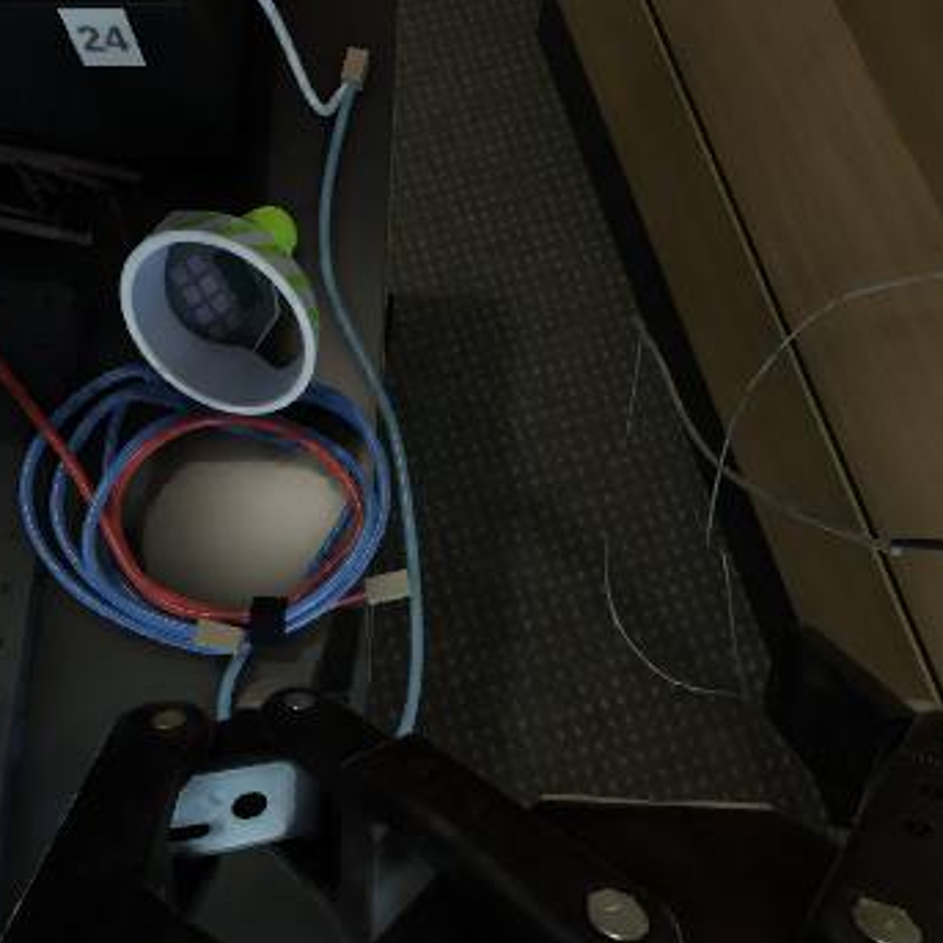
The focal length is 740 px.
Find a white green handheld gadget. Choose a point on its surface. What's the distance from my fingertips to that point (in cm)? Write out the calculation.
Where the fingertips would meet: at (557, 630), depth ≈ 17.1 cm
White green handheld gadget: at (174, 295), depth ≈ 35.1 cm
Ahead = object depth − fingertip depth = 35.1 − 17.1 = 18.0 cm
Right of the fingertips ≈ -14.5 cm
Down from the fingertips ≈ -14.5 cm
Total distance = √(ahead² + right² + down²) = √(18.0² + (-14.5)² + (-14.5)²) = 27.3 cm
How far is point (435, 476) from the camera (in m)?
1.156
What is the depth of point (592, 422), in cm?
117.1
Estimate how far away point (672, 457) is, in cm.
115.5
